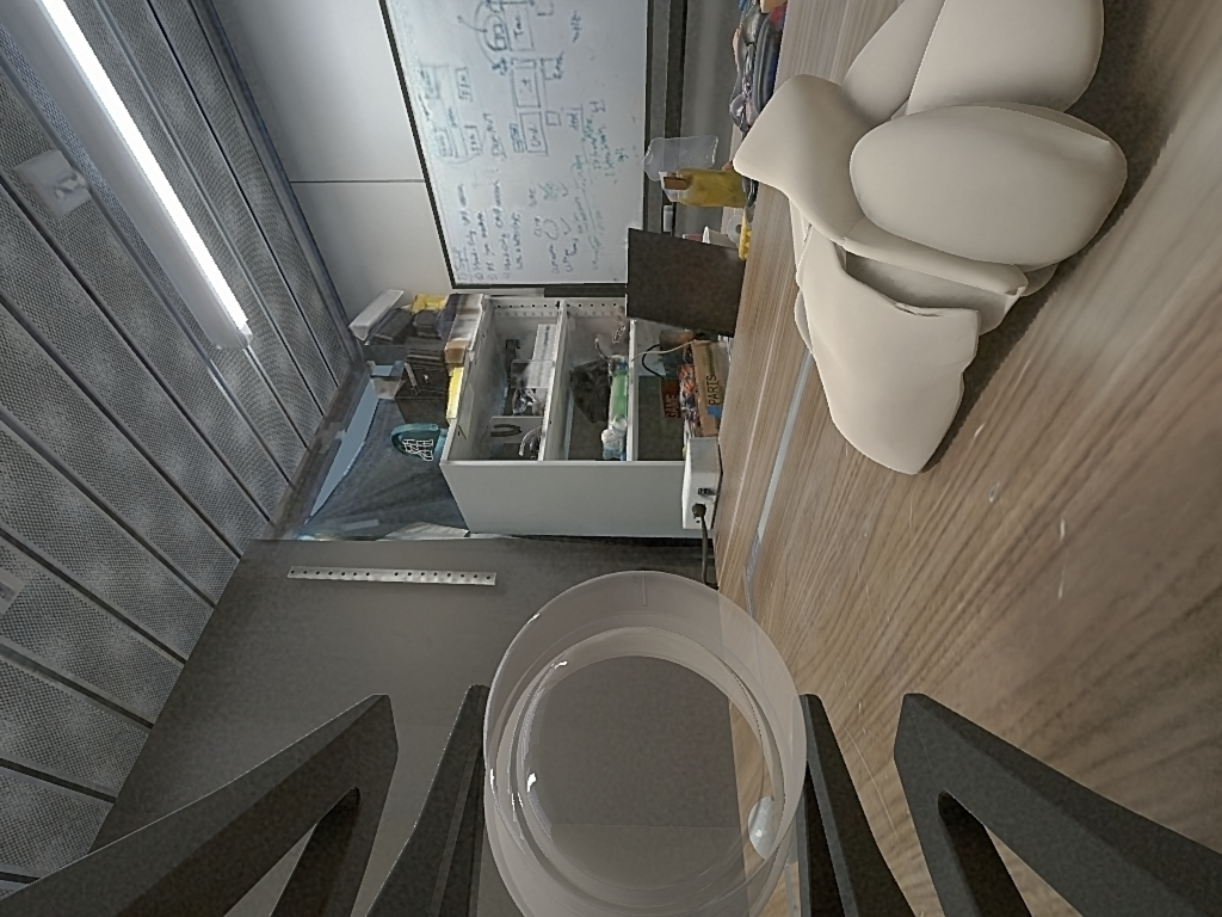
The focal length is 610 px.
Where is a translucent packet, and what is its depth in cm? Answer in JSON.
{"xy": [692, 180], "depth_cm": 81.3}
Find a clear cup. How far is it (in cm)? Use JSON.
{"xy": [594, 781], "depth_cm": 10.8}
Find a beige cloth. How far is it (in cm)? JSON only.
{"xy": [966, 227], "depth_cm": 17.0}
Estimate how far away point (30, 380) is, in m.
1.470
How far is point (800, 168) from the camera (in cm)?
21.3
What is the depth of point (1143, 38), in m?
0.151
